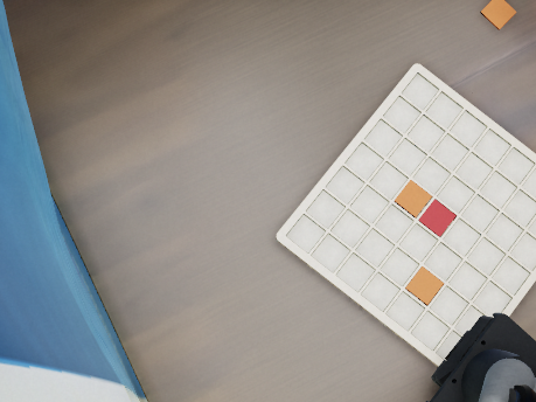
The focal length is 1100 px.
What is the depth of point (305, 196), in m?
1.026
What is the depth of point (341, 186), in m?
1.027
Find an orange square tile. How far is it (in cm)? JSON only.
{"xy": [427, 282], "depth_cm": 101.7}
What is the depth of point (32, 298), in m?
0.514
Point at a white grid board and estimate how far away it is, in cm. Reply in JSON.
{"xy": [413, 130], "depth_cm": 104.4}
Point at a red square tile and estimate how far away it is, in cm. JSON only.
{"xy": [438, 214], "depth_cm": 102.9}
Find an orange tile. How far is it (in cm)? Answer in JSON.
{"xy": [498, 16], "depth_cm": 107.5}
